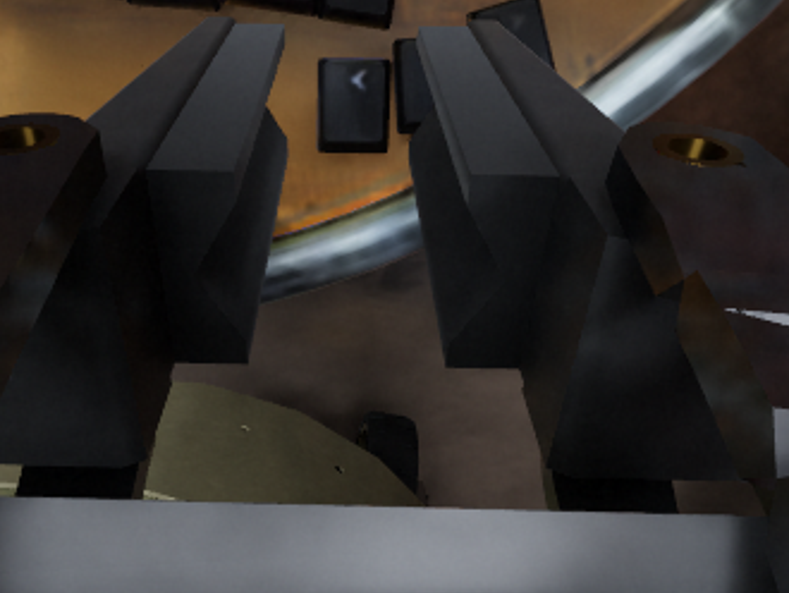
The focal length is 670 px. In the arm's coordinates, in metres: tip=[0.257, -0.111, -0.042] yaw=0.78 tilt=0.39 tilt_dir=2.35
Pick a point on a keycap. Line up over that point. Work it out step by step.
Keycap: pixel (357, 89)
Going straight down, the gripper lands at: (348, 105)
Error right in the image ~ 0.002 m
Error up in the image ~ 0.004 m
Image right, in the arm's axes = (cos(yaw), sin(yaw)) = (cos(0.78), sin(0.78)) = (0.711, 0.703)
Image up, in the arm's axes = (-sin(yaw), cos(yaw)) = (-0.703, 0.711)
Move = error right * image right + error up * image up = 0.002 * (0.711, 0.703) + 0.004 * (-0.703, 0.711) = (-0.001, 0.004) m
Goal = tip + move = (0.257, -0.111) + (-0.001, 0.004) = (0.256, -0.107) m
Length of the move = sqrt((-0.001)**2 + 0.004**2) = 0.004 m
Lined up already (within 0.02 m)? 0.004 < 0.02, so yes
